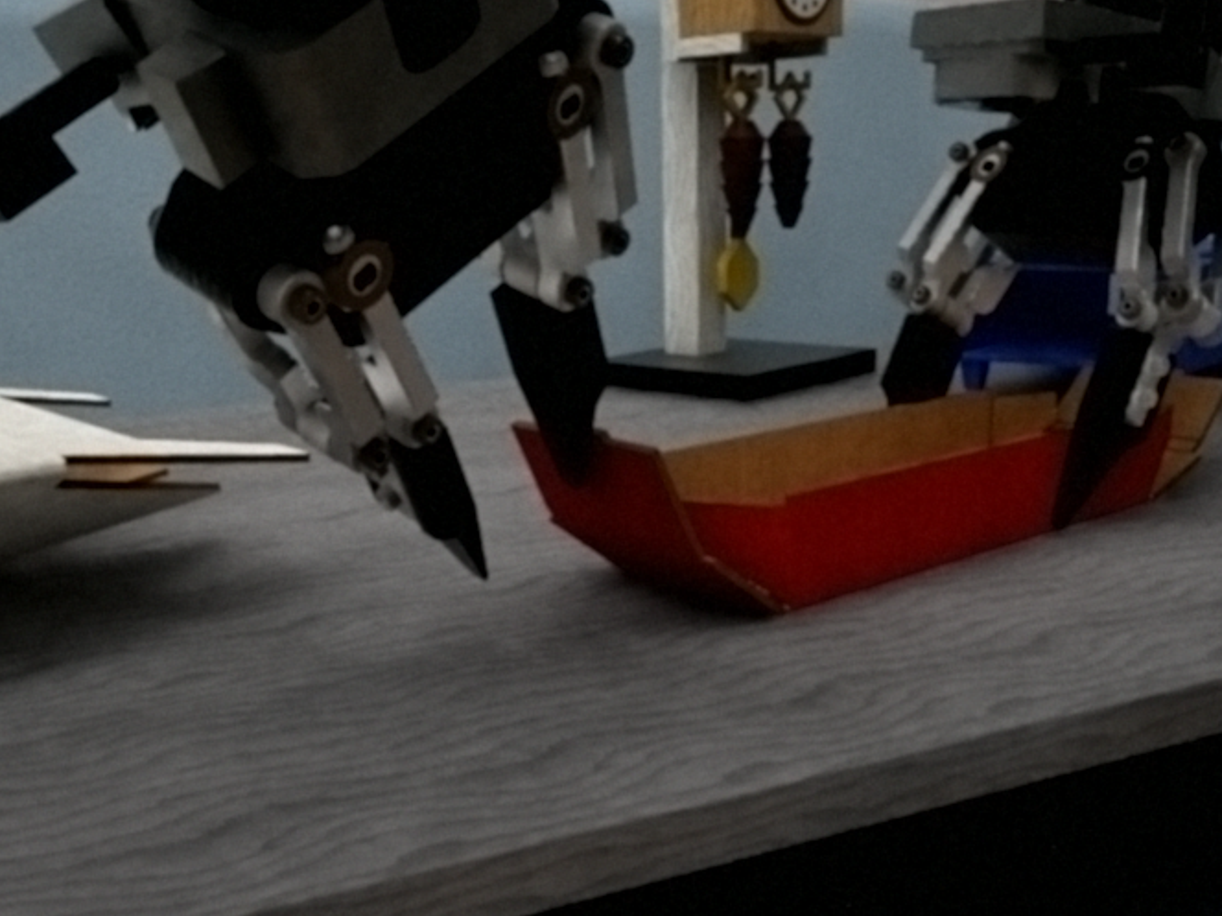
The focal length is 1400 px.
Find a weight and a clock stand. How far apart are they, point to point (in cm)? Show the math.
Weight: pixel (736, 177), depth ≈ 65.7 cm
Clock stand: pixel (681, 362), depth ≈ 69.4 cm
Gap in the image plane ≈ 8.5 cm
Depth gap = 69.4 - 65.7 = 3.7 cm
Distance = sqrt(gap in the image plane^2 + depth gap^2) = sqrt(8.5^2 + 3.7^2) = 9.3 cm
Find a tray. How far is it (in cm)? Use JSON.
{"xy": [893, 470], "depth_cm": 36.3}
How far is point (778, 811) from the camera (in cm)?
25.7
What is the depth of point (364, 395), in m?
0.250
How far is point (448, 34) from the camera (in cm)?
21.7
